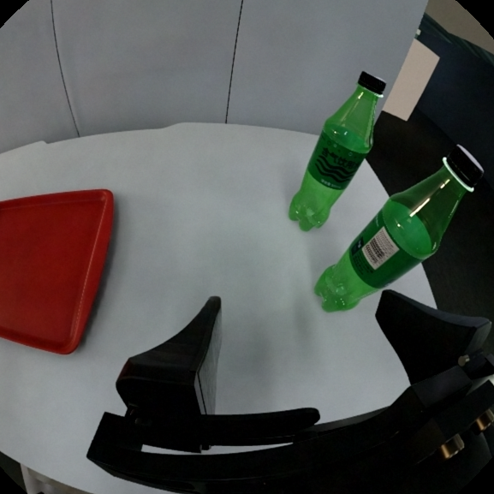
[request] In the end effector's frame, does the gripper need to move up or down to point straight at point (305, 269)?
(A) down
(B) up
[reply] (A) down
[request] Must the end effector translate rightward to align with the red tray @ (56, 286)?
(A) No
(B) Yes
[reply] (A) No
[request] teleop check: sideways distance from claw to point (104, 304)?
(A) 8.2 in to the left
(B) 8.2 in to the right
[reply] (A) 8.2 in to the left
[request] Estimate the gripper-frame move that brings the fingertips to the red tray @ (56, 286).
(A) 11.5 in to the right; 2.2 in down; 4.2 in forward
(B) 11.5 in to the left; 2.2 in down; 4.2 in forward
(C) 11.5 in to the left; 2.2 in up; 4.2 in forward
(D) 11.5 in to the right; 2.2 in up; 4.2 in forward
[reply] (B) 11.5 in to the left; 2.2 in down; 4.2 in forward
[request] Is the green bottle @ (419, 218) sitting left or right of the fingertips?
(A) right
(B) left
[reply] (A) right
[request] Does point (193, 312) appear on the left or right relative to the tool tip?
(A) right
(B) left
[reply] (B) left
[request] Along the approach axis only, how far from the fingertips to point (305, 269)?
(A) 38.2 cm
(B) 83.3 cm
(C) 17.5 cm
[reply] (C) 17.5 cm
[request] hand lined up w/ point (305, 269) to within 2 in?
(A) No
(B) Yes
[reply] (A) No
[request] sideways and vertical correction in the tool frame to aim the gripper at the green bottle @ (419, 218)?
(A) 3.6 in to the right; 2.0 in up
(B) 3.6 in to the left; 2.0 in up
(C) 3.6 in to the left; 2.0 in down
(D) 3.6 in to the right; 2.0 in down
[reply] (A) 3.6 in to the right; 2.0 in up
